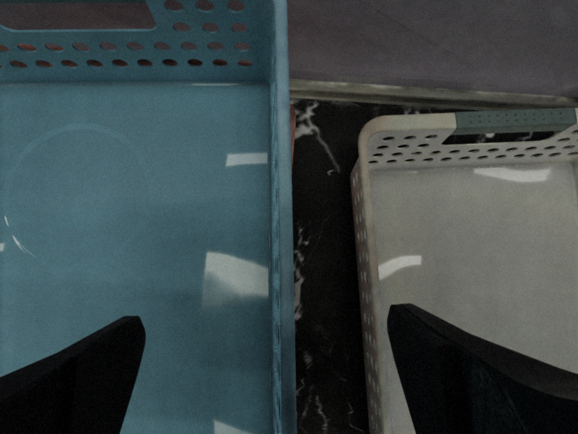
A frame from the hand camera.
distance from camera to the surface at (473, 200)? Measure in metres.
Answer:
about 0.336 metres
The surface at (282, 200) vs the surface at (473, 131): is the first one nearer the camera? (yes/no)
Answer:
yes
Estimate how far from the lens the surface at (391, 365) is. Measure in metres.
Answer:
about 0.316 metres
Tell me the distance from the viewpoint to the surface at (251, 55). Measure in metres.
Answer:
about 0.230 metres
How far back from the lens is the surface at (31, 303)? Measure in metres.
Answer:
about 0.236 metres
